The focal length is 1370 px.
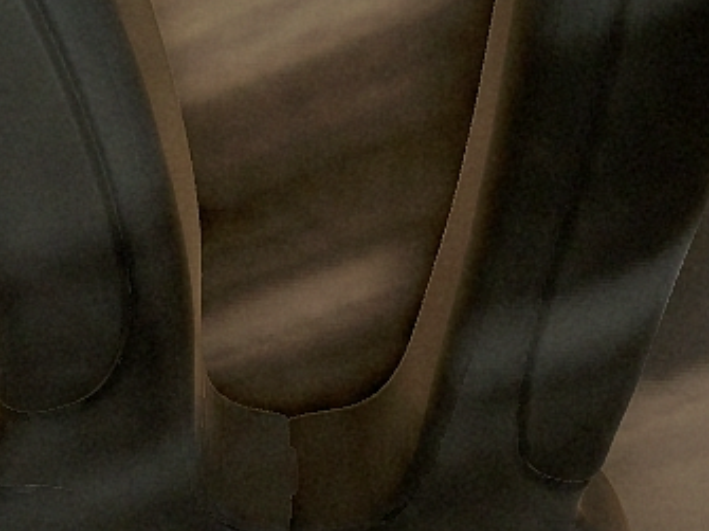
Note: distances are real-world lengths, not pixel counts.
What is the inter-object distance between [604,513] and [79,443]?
0.054 meters

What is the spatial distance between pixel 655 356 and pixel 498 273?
0.125ft

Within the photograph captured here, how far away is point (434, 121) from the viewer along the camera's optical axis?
0.130 m

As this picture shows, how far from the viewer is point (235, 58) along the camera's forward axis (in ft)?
0.412

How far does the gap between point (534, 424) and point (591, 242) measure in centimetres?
1.9

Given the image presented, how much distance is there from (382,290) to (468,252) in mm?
23

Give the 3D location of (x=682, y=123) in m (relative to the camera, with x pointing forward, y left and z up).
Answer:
(0.106, -0.025, 0.011)

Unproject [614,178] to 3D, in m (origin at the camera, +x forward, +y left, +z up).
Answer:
(0.108, -0.020, 0.007)

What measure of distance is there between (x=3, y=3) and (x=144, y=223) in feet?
0.070

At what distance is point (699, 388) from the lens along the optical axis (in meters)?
0.149

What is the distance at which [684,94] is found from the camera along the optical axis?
10.5 centimetres

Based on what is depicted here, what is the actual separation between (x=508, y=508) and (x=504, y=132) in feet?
0.124

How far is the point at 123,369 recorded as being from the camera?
0.384 feet

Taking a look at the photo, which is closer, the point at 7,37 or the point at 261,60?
the point at 7,37

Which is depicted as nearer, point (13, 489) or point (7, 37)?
point (7, 37)

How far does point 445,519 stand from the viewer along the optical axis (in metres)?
0.129

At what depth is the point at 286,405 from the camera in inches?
5.82

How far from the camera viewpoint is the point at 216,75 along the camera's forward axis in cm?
12.6

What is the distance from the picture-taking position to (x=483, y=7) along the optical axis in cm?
12.4

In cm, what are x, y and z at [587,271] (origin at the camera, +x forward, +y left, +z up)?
(11.3, -1.9, 0.0)
